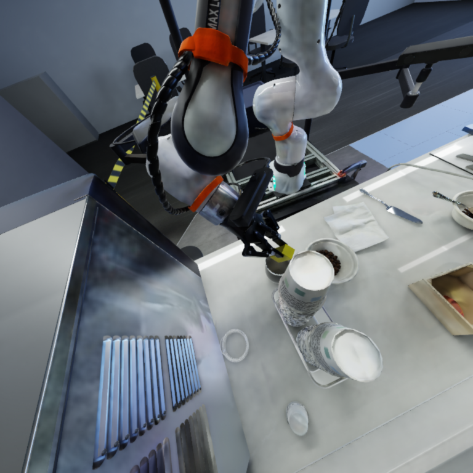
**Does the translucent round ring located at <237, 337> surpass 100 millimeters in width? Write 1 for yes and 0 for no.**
0

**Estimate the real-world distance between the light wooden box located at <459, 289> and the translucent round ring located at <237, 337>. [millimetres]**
635 millimeters.

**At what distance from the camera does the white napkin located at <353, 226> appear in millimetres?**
573 millimeters.

